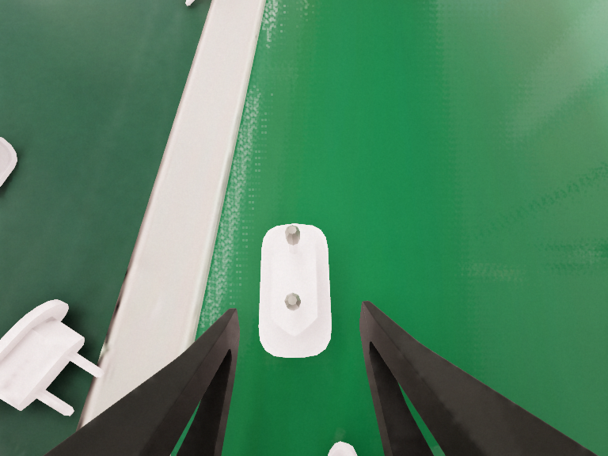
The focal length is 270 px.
Please compare the white charger at (328, 334) and the spot at (354, 232) and say which is nearer to the camera.
white charger at (328, 334)
How much distance separates the camera from the spot at (606, 172)? Answer in cm. Number only.
18.0
What depth does the camera see the spot at (237, 188) at? Answer in cm. Number only.
16.8
camera to the spot at (541, 58) distance pls
Answer in cm. Number only.
21.6
Give an estimate of the distance between the spot at (541, 58) and the white charger at (328, 334). Answer in cm. Number only.
27.4
Please verify whether the lens is less than 10 cm from the spot at (492, 51).
No.
How much more distant than the spot at (317, 442) is the spot at (470, 43)? Answer in cm. Number only.
9.5
